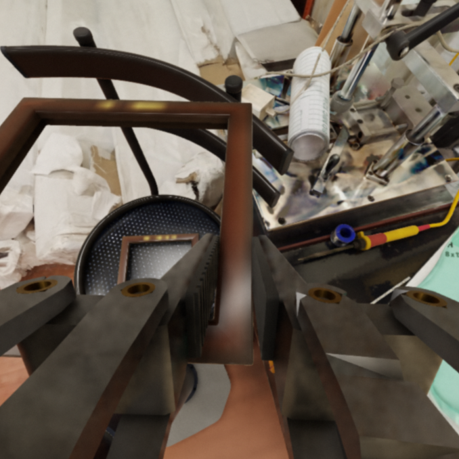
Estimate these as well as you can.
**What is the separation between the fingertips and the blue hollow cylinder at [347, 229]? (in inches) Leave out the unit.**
10.5

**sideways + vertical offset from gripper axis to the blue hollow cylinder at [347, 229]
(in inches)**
right 6.5, down 1.1

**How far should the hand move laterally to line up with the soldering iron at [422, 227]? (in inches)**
right 11.3

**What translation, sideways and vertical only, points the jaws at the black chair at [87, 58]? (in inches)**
left 7.8, up 7.5

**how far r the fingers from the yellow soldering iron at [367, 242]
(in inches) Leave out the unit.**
10.8

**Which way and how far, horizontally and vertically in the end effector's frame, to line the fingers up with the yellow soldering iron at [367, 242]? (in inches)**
right 7.4, down 1.7

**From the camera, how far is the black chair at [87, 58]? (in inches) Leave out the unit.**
11.0

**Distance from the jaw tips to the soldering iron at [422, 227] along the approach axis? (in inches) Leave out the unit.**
8.8

